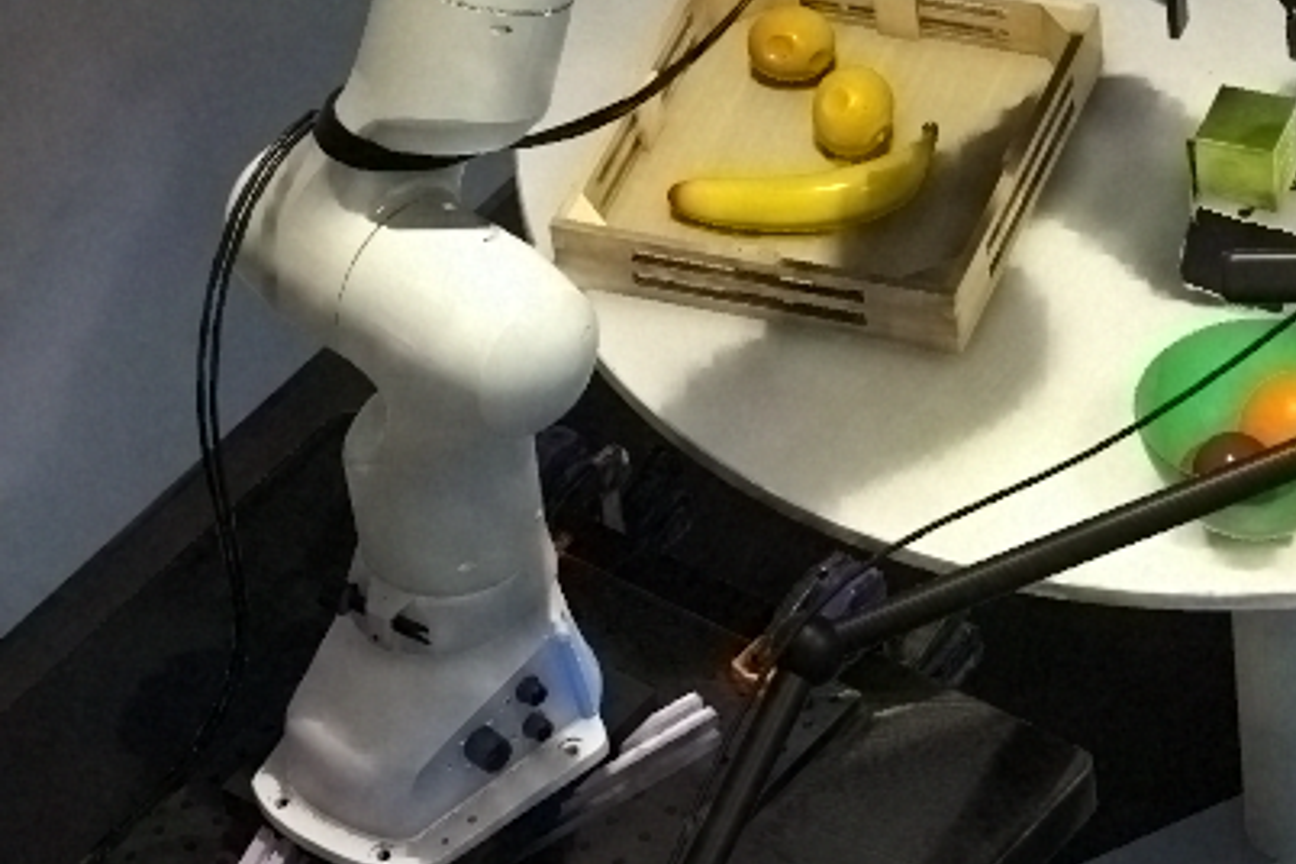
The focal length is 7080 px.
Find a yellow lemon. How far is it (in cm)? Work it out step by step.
Position in the image: (862, 124)
Edge pixels: (852, 65), (852, 154)
Span in the image = 154 - 65 = 89 px
Physical span ~ 6.0 cm
Distance = focal length * physical span / span in the image = 7080 * 6.0 / 89 = 477.3 cm
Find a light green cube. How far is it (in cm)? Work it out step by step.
Position in the image: (1233, 149)
Edge pixels: (1237, 202), (1259, 90)
Span in the image = sqrt((1259 - 1237)**2 + (202 - 90)**2) = 114 px
Physical span ~ 7.4 cm
Distance = focal length * physical span / span in the image = 7080 * 7.4 / 114 = 459.6 cm
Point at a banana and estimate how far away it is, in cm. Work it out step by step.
Position in the image: (865, 182)
Edge pixels: (699, 219), (927, 165)
Span in the image = sqrt((927 - 699)**2 + (219 - 165)**2) = 234 px
Physical span ~ 15.5 cm
Distance = focal length * physical span / span in the image = 7080 * 15.5 / 234 = 469.0 cm
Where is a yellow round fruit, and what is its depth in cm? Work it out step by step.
Position in the image: (772, 37)
Edge pixels: (747, 43), (834, 43)
Span in the image = 834 - 747 = 87 px
Physical span ~ 5.9 cm
Distance = focal length * physical span / span in the image = 7080 * 5.9 / 87 = 480.1 cm
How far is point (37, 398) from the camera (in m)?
5.427
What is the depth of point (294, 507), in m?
4.475
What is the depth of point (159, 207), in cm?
547.1
